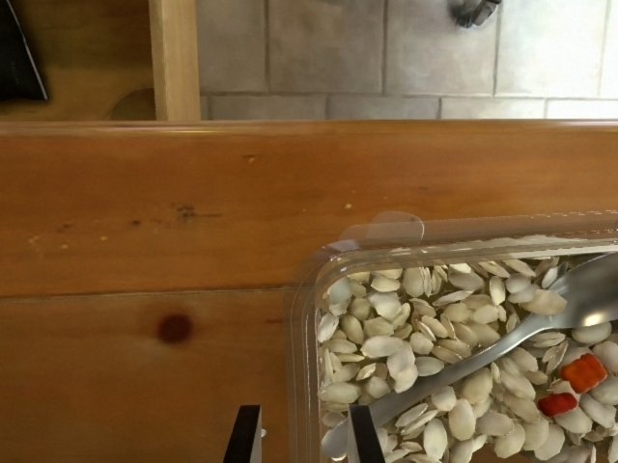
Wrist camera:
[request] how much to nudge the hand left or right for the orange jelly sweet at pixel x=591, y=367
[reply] Right 13.0 centimeters
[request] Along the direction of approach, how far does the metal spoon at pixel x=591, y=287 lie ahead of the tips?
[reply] 4.9 centimeters
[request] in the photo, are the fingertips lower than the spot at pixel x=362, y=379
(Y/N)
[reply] Y
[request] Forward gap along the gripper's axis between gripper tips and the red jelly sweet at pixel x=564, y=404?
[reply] 4.1 centimeters
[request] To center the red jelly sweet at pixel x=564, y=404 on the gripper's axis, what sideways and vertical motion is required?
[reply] Right 11.7 centimeters, down 1.5 centimeters
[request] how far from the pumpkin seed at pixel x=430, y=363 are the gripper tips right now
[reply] 7.5 centimeters
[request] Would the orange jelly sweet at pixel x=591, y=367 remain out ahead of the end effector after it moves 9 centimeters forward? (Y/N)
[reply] N
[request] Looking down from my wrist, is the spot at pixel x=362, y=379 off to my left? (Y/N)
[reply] N
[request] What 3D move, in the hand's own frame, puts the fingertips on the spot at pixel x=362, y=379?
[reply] Right 2.7 centimeters, down 1.1 centimeters, forward 5.6 centimeters
